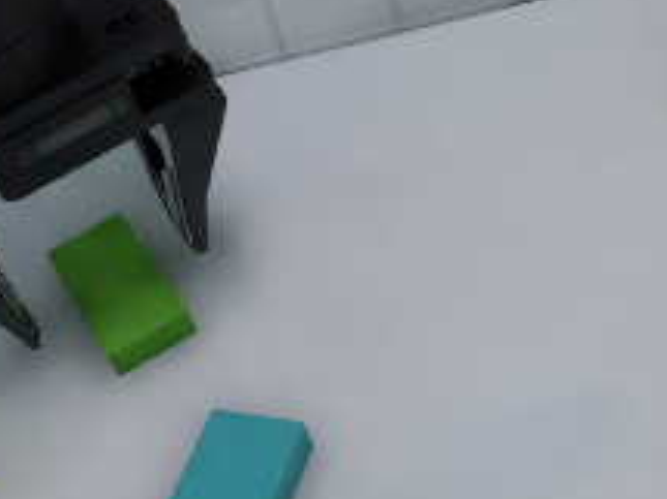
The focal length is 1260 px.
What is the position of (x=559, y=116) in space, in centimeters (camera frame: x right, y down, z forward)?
(7.9, -4.6, 45.2)

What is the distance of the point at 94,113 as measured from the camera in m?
0.351

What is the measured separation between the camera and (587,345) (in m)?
0.379

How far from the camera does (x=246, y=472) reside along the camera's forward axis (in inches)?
14.16

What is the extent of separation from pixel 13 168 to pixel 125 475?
10.3cm

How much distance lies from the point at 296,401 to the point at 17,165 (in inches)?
4.41

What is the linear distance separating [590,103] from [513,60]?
1.60 inches

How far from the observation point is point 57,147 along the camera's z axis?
35.1cm

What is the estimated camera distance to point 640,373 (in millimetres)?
367

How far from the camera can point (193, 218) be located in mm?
412

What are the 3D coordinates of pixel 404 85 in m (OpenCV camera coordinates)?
(0.027, -0.062, 0.485)

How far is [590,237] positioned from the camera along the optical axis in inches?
16.09

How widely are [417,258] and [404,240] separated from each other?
0.034 ft

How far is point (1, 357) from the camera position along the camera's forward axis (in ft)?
1.429
